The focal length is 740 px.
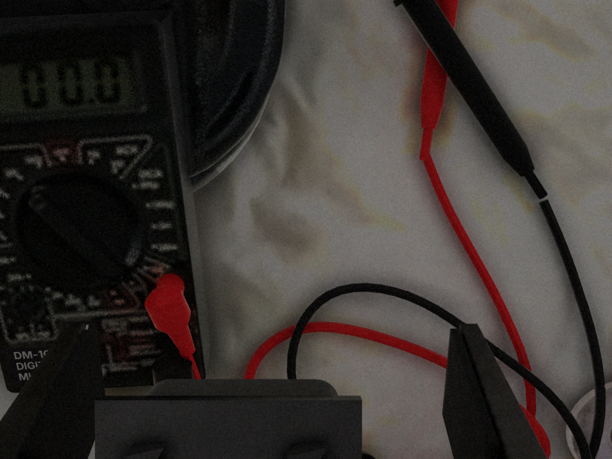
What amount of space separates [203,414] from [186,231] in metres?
0.159

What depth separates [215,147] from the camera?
23.8 centimetres

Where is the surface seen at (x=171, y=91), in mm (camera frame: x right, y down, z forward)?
(-39, -40, 215)

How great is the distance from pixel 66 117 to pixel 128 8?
0.042m

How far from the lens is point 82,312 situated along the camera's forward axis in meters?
0.239

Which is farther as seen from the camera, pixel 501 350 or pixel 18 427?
pixel 501 350

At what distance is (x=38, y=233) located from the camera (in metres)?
0.228

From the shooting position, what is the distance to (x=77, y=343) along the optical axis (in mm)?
162

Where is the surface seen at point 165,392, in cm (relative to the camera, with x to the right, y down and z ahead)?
(-1.6, 1.9, 8.4)

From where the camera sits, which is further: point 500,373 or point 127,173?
point 127,173

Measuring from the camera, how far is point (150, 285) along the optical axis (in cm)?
23.6

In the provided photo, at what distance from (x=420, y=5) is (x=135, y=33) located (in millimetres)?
103

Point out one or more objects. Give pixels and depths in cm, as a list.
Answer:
- red test probe (431,94): 26.8 cm
- black test probe (491,109): 26.1 cm

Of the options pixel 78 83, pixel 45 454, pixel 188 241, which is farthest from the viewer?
pixel 188 241

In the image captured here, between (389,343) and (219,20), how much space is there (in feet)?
0.420

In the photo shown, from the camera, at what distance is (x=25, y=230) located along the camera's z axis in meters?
0.227

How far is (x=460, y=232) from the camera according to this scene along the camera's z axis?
27.0cm

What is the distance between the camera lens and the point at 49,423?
138 millimetres
